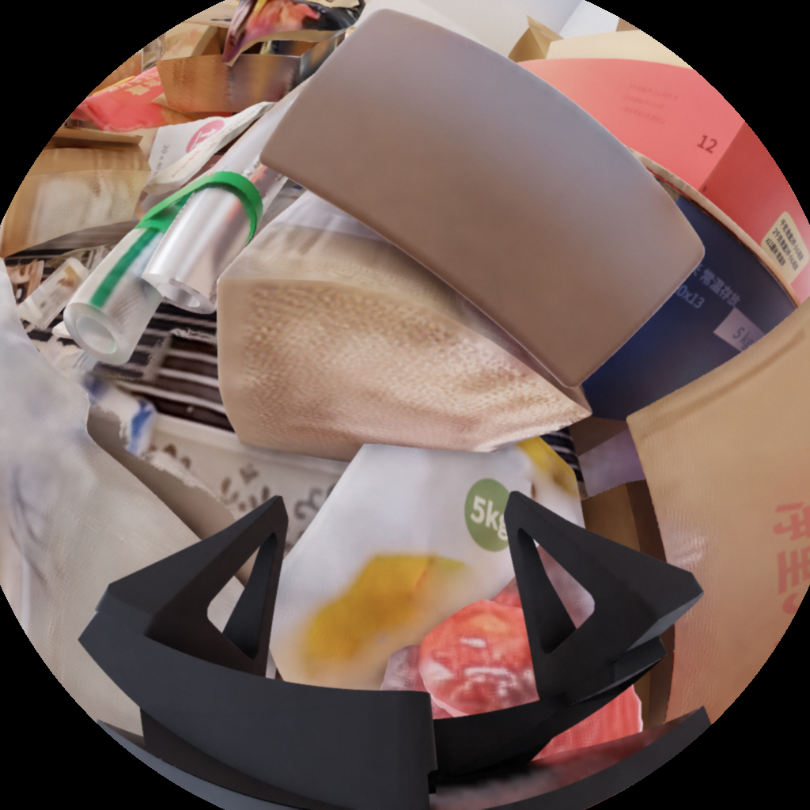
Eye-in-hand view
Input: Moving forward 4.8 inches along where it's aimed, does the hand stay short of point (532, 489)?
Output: No.
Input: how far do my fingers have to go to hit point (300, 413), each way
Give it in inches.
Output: 1.6 inches left, 1.0 inches up and 1.4 inches forward.
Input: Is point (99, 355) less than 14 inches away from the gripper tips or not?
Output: Yes.
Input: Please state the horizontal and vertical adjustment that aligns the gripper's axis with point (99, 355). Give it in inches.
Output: 8.2 inches left and 2.3 inches up.
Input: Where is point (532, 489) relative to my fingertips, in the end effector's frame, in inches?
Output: 4.3 inches right, 2.8 inches down and 3.3 inches forward.
